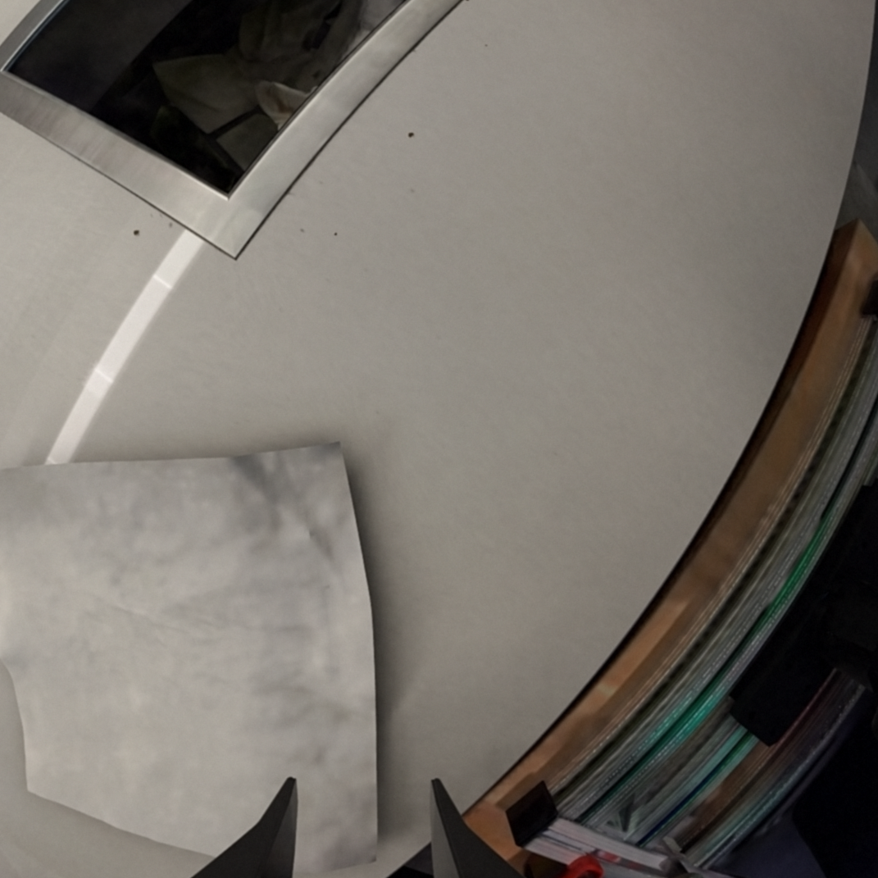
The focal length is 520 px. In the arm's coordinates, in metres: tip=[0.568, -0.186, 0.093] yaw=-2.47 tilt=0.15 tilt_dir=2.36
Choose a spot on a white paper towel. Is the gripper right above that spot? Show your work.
White paper towel: at (240, 600)
Where the gripper would land: (363, 745)
Error right in the picture: about -0.039 m
Error up in the picture: about 0.065 m
Picture right, in the arm's axes = (cos(yaw), sin(yaw)) = (cos(-2.47), sin(-2.47)) = (-0.783, -0.622)
Picture up, in the arm's axes = (-sin(yaw), cos(yaw)) = (0.622, -0.783)
Move = error right * picture right + error up * picture up = -0.039 * (-0.783, -0.622) + 0.065 * (0.622, -0.783) = (0.071, -0.027) m
Goal = tip + move = (0.568, -0.186) + (0.071, -0.027) = (0.639, -0.213) m
Length of the move = sqrt(0.071^2 + (-0.027)^2) = 0.076 m
Lined up (within 0.02 m)? 0.076 >= 0.02, so no
